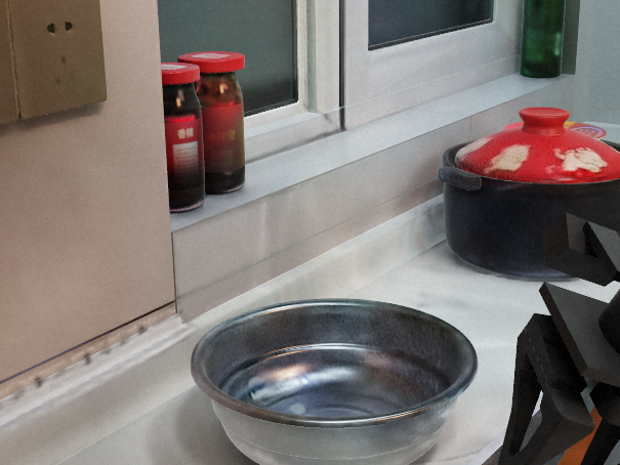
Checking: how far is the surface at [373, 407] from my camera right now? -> 0.862 m
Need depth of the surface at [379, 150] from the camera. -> 1.176 m
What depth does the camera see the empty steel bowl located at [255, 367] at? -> 0.875 m
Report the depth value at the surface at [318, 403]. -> 0.870 m
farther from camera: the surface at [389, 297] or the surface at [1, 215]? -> the surface at [389, 297]
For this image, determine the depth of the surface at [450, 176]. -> 1.143 m
